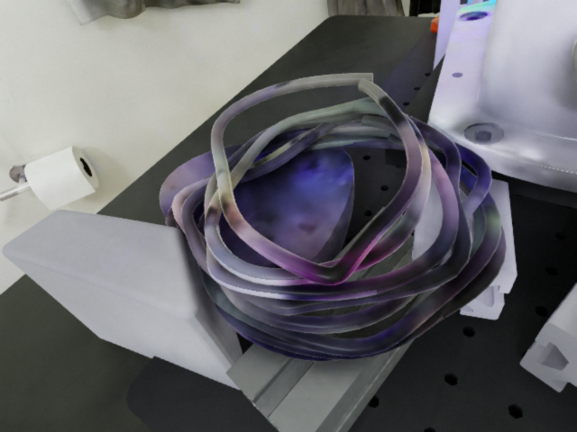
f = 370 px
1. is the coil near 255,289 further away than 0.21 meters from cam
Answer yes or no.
No
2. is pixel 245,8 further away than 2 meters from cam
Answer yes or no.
No
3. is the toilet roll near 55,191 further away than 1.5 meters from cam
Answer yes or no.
No
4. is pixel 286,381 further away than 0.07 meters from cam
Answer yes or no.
Yes
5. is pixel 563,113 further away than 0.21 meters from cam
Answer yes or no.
No
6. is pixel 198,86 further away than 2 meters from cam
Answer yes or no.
No
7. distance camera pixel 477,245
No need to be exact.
Approx. 0.14 meters
